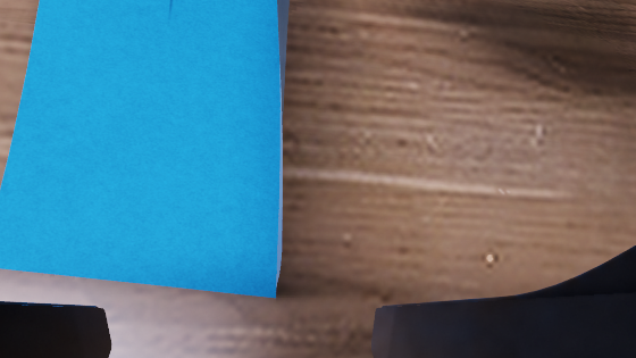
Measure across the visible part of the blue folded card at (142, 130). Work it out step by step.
Physical size ≈ 13.6 cm
Opposite edges: (17, 117), (282, 146)
Size in the image = √((282 - 17)² + (146 - 117)²) = 267 px
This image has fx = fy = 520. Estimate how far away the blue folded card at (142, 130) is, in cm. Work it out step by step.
Depth = focal length · physical size / size in the image = 520 · 13.6 / 267 = 26.5 cm
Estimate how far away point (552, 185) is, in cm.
30.8
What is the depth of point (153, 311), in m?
0.25
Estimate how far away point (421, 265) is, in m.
0.28
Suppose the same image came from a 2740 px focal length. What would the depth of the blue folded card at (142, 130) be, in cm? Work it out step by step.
Depth = focal length · physical size / size in the image = 2740 · 13.6 / 267 = 139.6 cm
